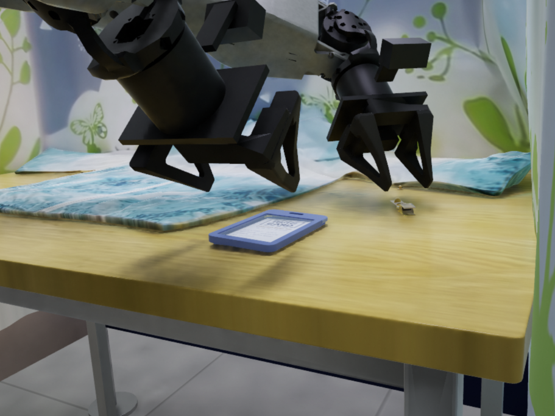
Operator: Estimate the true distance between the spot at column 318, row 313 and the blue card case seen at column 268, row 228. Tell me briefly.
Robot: ~16.7 cm
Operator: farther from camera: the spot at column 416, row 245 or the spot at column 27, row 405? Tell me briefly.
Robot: The spot at column 27, row 405 lies farther out.
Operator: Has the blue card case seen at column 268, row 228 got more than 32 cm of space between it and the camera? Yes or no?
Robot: yes
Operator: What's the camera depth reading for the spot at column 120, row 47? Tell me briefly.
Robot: I'd estimate 30.4 cm.
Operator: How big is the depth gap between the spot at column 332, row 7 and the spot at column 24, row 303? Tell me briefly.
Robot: 13.5 cm behind.
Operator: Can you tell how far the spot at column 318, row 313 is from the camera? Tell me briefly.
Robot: 29.5 cm or so.
